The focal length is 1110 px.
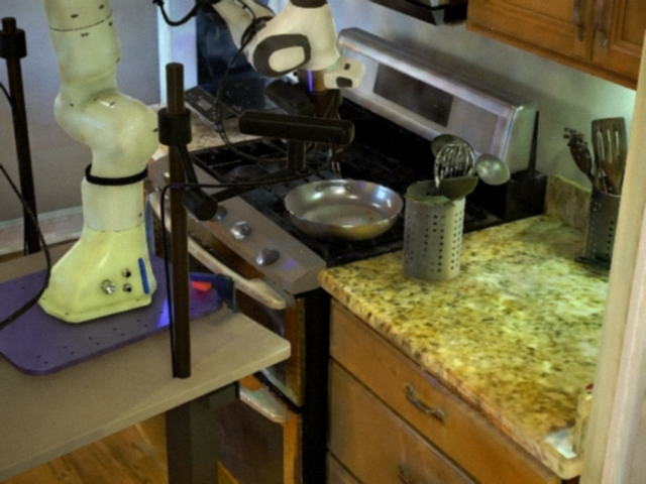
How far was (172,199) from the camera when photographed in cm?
173.3

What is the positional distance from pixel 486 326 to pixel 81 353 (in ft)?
2.524

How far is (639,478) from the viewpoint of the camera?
5.241ft

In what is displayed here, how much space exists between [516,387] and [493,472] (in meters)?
0.157

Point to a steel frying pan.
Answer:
(378, 209)

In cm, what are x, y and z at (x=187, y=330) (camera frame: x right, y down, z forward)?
(-22.5, 14.7, 183.8)

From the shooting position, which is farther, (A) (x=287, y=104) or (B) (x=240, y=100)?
(B) (x=240, y=100)

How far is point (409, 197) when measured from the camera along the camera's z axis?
2135 millimetres

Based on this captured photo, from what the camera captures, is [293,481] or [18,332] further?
[293,481]

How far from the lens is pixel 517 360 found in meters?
2.027

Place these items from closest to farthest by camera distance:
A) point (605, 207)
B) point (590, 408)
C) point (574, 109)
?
1. point (590, 408)
2. point (605, 207)
3. point (574, 109)

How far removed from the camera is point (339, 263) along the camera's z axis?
236.3 centimetres

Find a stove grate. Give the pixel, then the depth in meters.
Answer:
(380,153), 2.912 meters

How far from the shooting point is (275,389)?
254.8 centimetres

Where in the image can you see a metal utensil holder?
(452, 240)

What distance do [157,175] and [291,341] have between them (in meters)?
0.671

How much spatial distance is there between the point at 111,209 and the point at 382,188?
0.781 m

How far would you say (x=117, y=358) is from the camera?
192.8 cm

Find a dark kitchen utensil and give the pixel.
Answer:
(581, 156)

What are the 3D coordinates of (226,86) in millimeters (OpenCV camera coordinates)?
(-286, -463, 3285)

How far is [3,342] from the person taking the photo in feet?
6.307
